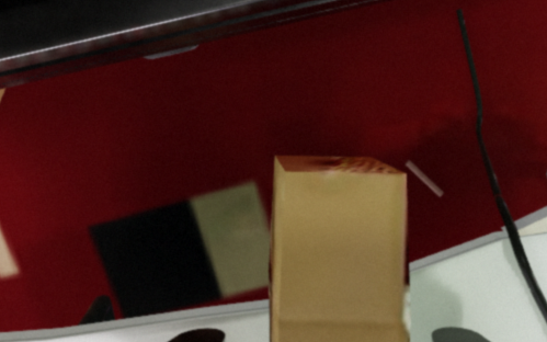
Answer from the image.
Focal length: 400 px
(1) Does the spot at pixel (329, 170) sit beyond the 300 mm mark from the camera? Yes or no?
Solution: no
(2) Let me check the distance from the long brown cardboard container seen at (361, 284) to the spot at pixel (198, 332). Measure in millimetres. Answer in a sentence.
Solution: They're about 95 mm apart.
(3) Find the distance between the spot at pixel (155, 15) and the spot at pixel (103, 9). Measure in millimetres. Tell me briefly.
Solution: Straight line: 18 mm.
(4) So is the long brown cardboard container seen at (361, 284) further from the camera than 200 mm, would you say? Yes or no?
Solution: no
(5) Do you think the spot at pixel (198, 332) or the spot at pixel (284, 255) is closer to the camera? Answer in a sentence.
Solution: It's the spot at pixel (284, 255).
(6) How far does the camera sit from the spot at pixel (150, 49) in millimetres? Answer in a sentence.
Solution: The depth is 186 mm.
